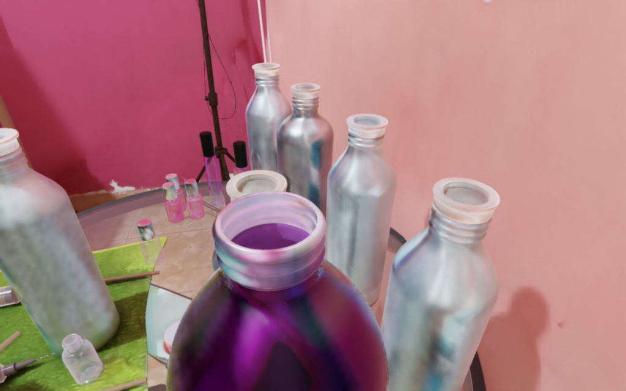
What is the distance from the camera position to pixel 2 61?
1431mm

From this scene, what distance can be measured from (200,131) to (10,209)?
1572 millimetres

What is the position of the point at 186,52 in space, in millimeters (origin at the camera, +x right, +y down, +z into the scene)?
(-563, -637, 1564)

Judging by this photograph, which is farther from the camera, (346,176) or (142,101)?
(142,101)

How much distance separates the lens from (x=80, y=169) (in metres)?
1.721

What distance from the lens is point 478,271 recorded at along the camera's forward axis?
0.201 m

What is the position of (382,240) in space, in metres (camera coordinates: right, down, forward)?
(0.069, 0.045, 0.347)

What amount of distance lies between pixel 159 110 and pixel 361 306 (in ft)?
5.775

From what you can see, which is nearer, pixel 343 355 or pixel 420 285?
pixel 343 355

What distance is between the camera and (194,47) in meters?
1.561

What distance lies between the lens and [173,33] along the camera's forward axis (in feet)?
4.968

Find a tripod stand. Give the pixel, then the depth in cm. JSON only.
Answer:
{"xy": [224, 173], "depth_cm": 156.4}

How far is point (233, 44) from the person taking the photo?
1588 mm

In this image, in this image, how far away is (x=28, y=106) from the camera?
5.031 ft

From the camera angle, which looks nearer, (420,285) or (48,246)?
(420,285)

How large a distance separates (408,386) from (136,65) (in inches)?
67.07

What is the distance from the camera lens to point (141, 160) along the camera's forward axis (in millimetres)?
1765

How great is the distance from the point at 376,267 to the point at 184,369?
270 mm
